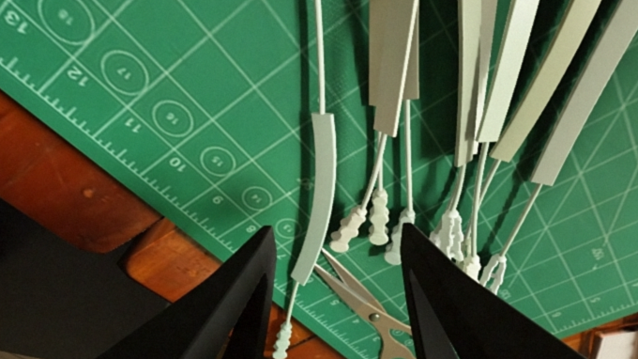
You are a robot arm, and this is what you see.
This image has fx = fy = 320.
claw tip to the white plastic strip near (302, 267) distance	3.2 in
the surface at (587, 34) z-depth	5.0 in
wrist-cam fingertip alignment to the surface at (496, 24)	right 2.4 in; up 2.4 in
TCP centering move for the surface at (587, 34)	right 3.9 in; up 2.2 in
